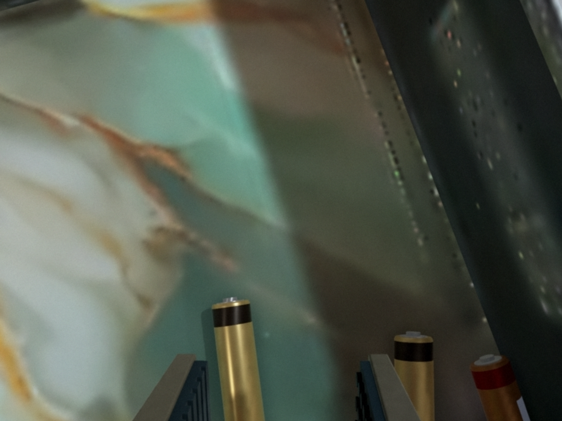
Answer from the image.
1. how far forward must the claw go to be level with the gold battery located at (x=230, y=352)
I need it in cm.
5.5 cm.
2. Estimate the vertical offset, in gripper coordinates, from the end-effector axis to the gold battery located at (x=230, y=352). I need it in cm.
1.8 cm down.
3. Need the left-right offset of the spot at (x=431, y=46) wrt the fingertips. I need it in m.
0.045 m to the right.
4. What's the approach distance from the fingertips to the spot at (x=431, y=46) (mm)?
64 mm.
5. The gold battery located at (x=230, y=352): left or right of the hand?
Left.
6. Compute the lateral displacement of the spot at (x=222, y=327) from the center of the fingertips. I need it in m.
0.024 m to the left.
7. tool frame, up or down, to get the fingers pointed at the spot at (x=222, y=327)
Down.
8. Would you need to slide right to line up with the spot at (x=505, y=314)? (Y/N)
Y.
